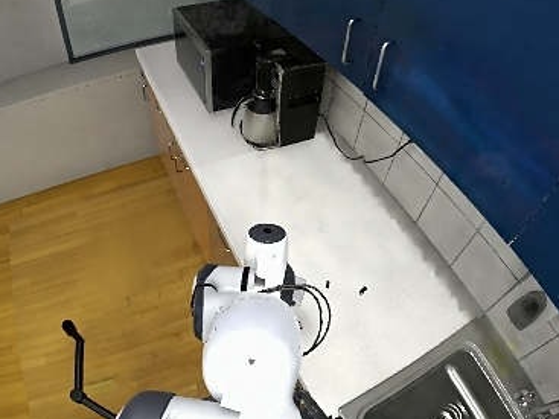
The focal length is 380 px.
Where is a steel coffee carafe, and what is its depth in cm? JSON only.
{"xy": [255, 124], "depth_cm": 144.3}
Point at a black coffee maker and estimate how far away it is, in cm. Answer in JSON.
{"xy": [297, 122], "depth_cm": 143.4}
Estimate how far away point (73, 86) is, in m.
2.078
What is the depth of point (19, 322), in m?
1.825
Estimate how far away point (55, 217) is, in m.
2.336
